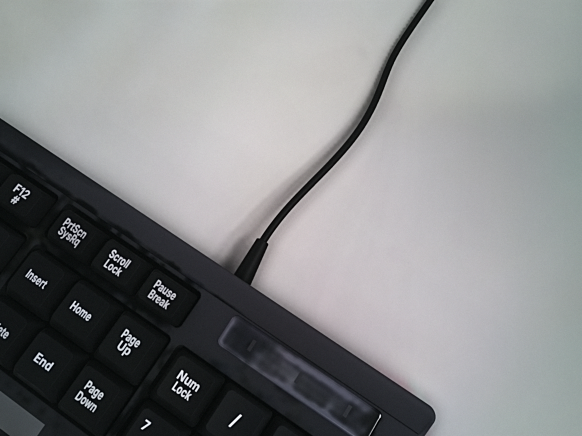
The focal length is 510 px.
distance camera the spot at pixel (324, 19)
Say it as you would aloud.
Two hundred twenty-eight millimetres.
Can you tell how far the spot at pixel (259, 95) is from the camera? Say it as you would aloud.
Two hundred eighteen millimetres.
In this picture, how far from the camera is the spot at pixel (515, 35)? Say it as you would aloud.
Two hundred twenty-seven millimetres.
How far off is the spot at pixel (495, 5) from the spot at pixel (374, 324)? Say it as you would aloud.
One hundred fifty-three millimetres.
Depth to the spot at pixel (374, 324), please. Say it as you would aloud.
One hundred ninety-three millimetres.
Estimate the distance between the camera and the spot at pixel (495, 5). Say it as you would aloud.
Two hundred thirty-one millimetres.
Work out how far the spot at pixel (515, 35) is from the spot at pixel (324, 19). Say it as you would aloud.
Eighty-five millimetres.
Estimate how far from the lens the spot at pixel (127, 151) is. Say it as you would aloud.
Two hundred ten millimetres.
